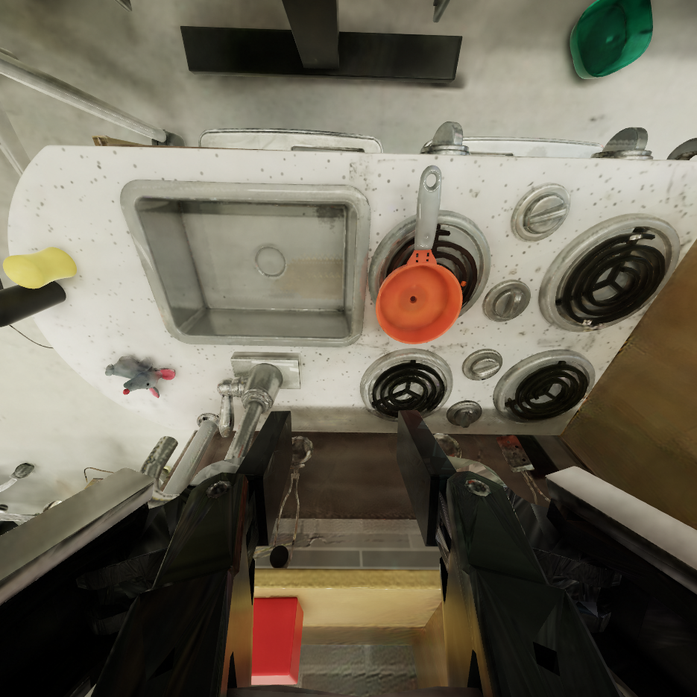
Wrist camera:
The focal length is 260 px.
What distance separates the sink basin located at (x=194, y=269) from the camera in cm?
roughly 35.5 cm
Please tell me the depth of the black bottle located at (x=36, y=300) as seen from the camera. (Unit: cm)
roughly 27.0 cm
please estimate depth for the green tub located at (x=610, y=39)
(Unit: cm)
roughly 60.0 cm
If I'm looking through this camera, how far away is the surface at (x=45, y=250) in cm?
roughly 26.6 cm
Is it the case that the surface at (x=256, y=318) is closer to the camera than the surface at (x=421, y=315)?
no
